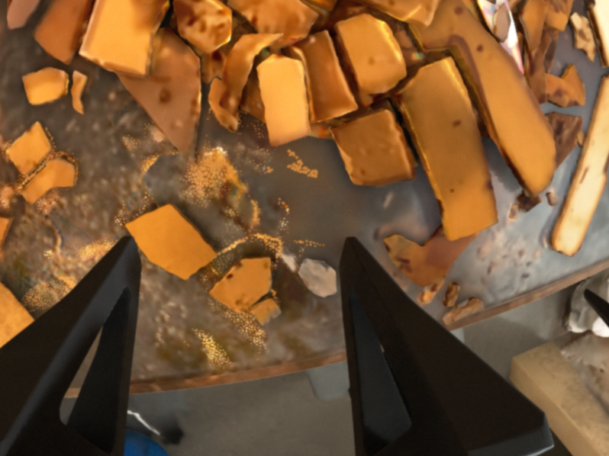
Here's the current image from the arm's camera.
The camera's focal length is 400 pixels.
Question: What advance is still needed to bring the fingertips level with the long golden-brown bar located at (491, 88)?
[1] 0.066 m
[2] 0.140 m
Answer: 2

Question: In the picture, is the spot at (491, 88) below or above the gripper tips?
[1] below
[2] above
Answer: 2

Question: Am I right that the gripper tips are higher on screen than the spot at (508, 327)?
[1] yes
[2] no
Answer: 1

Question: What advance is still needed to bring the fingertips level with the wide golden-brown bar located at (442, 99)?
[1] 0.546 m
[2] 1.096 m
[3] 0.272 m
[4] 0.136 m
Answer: 4

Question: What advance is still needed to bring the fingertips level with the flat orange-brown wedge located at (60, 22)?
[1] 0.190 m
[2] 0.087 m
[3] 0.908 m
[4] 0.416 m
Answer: 1

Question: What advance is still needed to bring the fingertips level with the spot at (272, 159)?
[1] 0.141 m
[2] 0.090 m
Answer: 1

